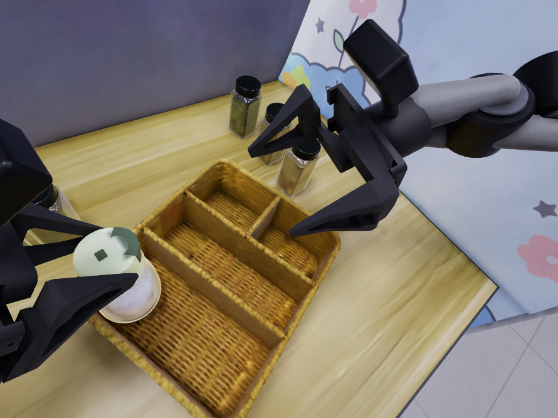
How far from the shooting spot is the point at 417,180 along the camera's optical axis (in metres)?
0.539

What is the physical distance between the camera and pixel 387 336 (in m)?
0.417

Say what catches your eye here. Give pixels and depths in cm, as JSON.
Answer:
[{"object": "green herb jar", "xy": [244, 128], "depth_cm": 52.7}, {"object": "spice jar", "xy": [301, 169], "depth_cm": 44.1}]

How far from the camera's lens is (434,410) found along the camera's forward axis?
1.089m

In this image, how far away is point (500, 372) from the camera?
1.215 metres

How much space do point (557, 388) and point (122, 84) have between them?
1826 millimetres

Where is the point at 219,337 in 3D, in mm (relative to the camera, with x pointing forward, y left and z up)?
(364, 73, -156)

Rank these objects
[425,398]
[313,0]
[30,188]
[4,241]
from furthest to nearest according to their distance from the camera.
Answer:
[425,398] → [313,0] → [4,241] → [30,188]

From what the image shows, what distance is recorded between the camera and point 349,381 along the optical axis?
0.377 m

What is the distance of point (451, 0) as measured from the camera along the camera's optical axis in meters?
0.389

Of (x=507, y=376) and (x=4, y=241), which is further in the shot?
(x=507, y=376)

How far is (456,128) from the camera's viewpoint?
254 millimetres

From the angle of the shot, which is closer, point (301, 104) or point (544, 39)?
point (301, 104)

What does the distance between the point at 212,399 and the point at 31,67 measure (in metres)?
0.468

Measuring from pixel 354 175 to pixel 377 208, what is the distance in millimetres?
362

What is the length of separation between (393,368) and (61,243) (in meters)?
0.405

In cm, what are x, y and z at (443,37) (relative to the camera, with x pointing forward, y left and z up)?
(41.6, -23.5, 24.7)

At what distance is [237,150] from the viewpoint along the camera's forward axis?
0.537 m
